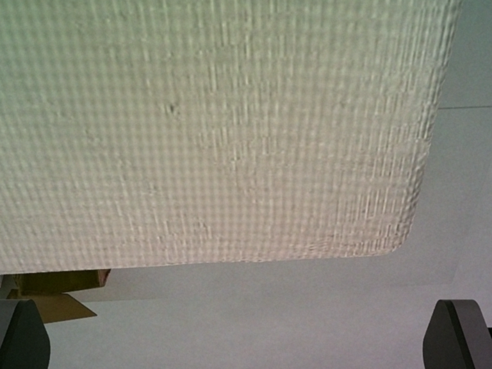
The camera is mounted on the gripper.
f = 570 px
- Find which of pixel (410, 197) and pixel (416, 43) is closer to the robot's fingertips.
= pixel (416, 43)
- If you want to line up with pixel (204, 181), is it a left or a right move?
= left
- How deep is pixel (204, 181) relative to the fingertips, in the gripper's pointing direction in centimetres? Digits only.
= 29.1
